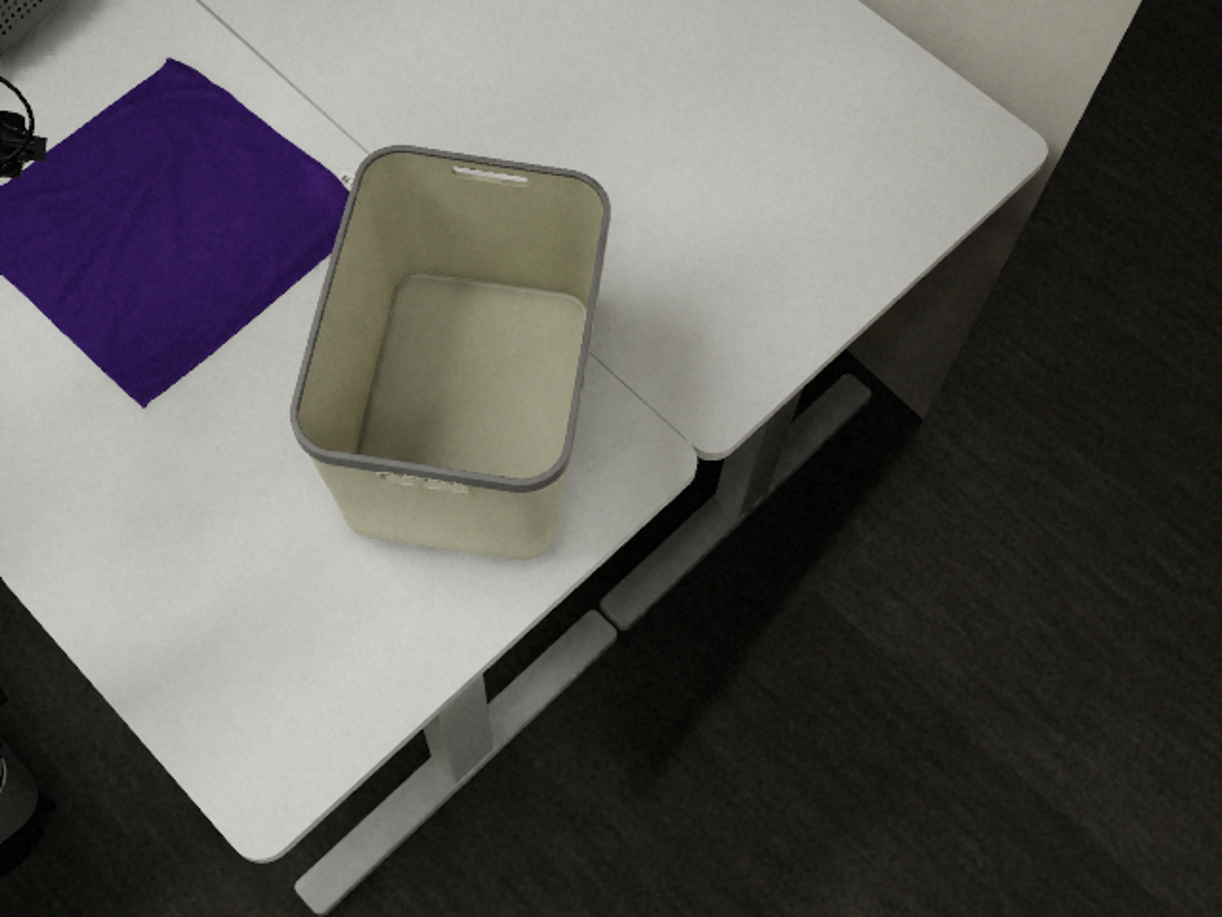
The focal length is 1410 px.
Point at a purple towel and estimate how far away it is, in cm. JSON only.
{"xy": [126, 239], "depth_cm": 156.1}
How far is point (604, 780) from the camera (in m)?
2.071
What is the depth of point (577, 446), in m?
1.476
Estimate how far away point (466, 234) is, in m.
1.485
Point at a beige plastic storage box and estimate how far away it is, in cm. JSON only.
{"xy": [434, 285], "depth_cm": 155.0}
